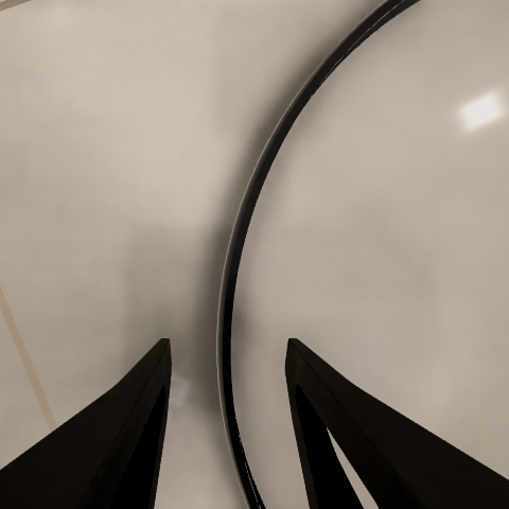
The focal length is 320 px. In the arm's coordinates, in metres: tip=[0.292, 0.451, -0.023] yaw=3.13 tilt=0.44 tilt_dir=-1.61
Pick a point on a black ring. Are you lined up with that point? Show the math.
Black ring: pixel (373, 19)
Going straight down, the gripper lands at: (228, 347)
Offset right in the image ≈ 0.052 m
Offset up in the image ≈ 0.119 m
Image right, in the arm's axes = (cos(yaw), sin(yaw)) = (cos(3.13), sin(3.13)) = (-1.000, 0.012)
Image up, in the arm's axes = (-sin(yaw), cos(yaw)) = (-0.012, -1.000)
Move = offset right · image right + offset up · image up = 0.052 · (-1.000, 0.012) + 0.119 · (-0.012, -1.000) = (-0.053, -0.118) m
New position = tip + move = (0.292, 0.451) + (-0.053, -0.118) = (0.239, 0.333) m
Distance to move = √((-0.053)² + (-0.118)²) = 0.129 m
Lined up (within 0.02 m)? 0.129 ≥ 0.02, so no
